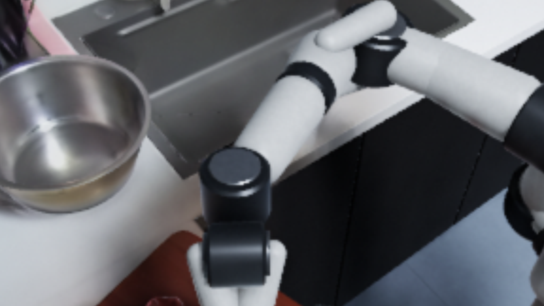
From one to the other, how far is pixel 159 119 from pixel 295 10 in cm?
40.0

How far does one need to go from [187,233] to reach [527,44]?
84.5 centimetres

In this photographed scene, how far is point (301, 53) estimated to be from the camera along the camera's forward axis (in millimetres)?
773

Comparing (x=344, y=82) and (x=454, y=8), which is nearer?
(x=344, y=82)

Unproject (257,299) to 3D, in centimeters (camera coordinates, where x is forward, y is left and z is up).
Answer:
(64.0, 1.2, -13.0)

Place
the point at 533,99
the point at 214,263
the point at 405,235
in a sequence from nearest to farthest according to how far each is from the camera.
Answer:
the point at 214,263
the point at 533,99
the point at 405,235

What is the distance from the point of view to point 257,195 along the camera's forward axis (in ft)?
2.093

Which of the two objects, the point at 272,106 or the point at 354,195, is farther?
the point at 354,195

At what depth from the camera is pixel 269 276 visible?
63.8cm

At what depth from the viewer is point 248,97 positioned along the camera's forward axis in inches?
59.54

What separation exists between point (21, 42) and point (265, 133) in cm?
71.5

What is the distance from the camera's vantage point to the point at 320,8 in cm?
166.1

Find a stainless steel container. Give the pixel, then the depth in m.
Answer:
(46,121), 1.171 m

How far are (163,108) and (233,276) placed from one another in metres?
0.908

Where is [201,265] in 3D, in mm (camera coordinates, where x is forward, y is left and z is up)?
(634, 61, -98)

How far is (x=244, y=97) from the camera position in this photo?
1512 millimetres

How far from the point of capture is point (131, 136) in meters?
1.145

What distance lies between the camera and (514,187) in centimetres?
86.6
